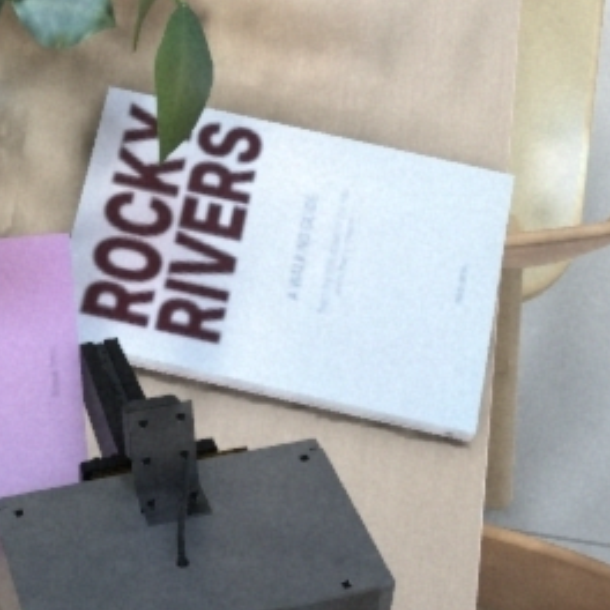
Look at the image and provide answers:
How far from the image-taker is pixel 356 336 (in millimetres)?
915

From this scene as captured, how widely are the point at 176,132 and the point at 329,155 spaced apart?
0.839 feet

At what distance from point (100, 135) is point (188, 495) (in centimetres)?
32.4

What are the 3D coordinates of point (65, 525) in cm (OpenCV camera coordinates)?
(-9.5, 8.7, 64.9)

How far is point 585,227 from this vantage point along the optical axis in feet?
3.31

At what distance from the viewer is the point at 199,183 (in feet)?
3.05

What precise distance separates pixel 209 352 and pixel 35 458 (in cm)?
18.7

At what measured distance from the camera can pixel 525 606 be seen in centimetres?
102.1

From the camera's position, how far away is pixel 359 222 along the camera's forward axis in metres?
0.94

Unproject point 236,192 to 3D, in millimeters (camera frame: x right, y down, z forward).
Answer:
(-39, -64, 930)

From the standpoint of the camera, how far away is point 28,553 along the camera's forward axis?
63.6cm

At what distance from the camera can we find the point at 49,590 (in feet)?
2.04

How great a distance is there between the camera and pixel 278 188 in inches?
36.78

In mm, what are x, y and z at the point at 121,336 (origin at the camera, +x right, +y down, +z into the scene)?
(-101, 17, 897)

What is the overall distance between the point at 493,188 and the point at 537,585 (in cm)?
23.6

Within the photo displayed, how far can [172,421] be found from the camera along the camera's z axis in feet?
2.17

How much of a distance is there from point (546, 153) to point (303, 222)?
44.8 centimetres

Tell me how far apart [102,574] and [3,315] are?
0.541 ft
